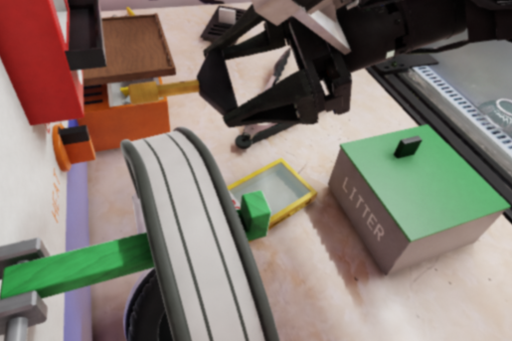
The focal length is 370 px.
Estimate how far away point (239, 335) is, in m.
0.12
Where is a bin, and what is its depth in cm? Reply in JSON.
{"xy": [416, 214], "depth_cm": 36.5}
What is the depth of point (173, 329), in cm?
11.5
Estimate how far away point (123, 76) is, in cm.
42.3
